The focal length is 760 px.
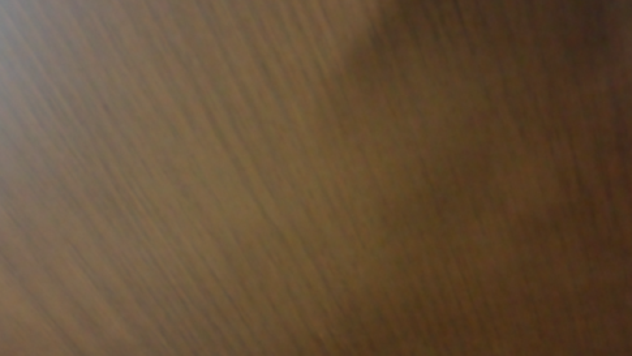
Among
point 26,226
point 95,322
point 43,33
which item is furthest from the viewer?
point 95,322

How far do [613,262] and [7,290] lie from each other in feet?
0.564

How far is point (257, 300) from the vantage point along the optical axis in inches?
8.65

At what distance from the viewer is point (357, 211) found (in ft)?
0.663

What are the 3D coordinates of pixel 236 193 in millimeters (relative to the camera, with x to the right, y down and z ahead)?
(-21, 4, 197)

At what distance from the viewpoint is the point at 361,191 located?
0.198m

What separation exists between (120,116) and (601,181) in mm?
124

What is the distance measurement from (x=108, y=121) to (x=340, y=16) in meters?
0.062

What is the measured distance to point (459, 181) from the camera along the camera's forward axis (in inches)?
7.77

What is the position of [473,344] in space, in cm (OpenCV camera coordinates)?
(4.9, 5.2, 23.4)

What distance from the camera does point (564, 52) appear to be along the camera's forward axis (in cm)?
17.7

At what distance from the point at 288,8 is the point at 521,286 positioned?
109mm

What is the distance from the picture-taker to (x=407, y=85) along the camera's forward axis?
7.09 inches

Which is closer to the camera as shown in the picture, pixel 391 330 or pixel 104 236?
pixel 104 236

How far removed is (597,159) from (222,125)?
0.096 m

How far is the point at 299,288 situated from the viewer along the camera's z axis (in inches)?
8.57

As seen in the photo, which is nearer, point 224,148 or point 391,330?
point 224,148

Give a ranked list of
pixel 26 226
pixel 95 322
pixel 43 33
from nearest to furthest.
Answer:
pixel 43 33 → pixel 26 226 → pixel 95 322

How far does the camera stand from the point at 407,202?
20.1 centimetres

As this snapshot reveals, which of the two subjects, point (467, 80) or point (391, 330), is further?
point (391, 330)

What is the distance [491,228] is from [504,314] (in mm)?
35

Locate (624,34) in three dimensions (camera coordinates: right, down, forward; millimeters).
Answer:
(71, -33, 174)

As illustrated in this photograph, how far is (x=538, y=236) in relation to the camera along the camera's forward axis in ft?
0.687
